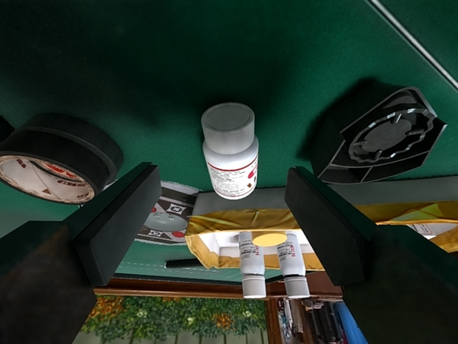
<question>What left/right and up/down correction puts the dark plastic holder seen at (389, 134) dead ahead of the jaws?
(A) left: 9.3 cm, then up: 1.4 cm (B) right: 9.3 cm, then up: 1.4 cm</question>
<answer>(B) right: 9.3 cm, then up: 1.4 cm</answer>
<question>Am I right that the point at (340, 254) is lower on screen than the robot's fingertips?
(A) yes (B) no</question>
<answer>(A) yes</answer>
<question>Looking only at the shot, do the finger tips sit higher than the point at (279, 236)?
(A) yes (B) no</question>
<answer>(A) yes</answer>
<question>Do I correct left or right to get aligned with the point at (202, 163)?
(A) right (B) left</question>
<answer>(B) left</answer>
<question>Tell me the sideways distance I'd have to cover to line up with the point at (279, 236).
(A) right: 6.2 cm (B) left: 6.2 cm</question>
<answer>(A) right: 6.2 cm</answer>
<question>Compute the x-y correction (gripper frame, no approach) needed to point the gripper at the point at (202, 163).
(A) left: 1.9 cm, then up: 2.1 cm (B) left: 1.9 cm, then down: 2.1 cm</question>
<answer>(B) left: 1.9 cm, then down: 2.1 cm</answer>
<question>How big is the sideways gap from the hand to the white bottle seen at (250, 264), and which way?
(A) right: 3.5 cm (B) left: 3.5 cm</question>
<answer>(A) right: 3.5 cm</answer>
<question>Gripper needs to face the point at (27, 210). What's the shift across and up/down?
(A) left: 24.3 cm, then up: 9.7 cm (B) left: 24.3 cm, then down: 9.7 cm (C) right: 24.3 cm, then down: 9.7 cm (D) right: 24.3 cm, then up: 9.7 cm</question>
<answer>(B) left: 24.3 cm, then down: 9.7 cm</answer>
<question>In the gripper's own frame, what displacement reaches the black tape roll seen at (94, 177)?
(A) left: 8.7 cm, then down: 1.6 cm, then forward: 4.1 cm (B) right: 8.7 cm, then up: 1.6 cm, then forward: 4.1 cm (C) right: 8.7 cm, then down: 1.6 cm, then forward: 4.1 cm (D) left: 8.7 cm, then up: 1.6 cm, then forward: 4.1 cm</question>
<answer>(A) left: 8.7 cm, then down: 1.6 cm, then forward: 4.1 cm</answer>
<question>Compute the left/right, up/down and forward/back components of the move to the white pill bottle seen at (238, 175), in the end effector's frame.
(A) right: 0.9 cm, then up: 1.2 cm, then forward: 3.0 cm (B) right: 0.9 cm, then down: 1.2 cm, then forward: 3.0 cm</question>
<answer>(B) right: 0.9 cm, then down: 1.2 cm, then forward: 3.0 cm</answer>
